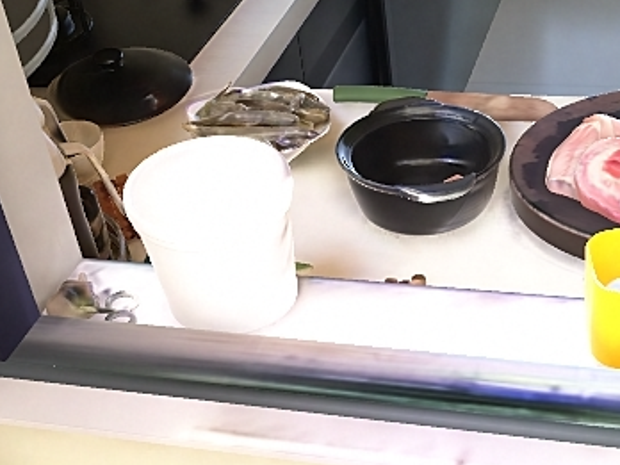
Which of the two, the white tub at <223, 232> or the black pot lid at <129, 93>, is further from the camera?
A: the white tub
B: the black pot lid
B
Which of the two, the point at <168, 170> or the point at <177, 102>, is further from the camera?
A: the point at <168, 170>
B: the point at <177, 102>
B
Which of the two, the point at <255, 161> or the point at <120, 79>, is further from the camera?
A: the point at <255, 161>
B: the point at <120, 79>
B
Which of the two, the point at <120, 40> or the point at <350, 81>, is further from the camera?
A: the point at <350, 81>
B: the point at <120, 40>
A
